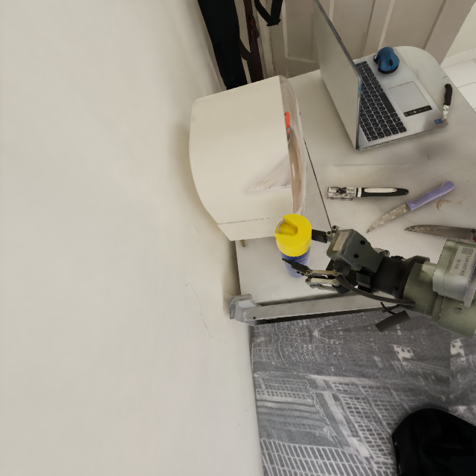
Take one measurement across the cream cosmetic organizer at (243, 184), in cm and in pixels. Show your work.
Physical size ≈ 30.5 cm
Opposite edges: (230, 89), (272, 235)
Size in pixels = √((272 - 230)² + (235 - 89)²) = 152 px
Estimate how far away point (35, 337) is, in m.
0.151
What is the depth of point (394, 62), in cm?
68.9
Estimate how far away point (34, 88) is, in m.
0.186
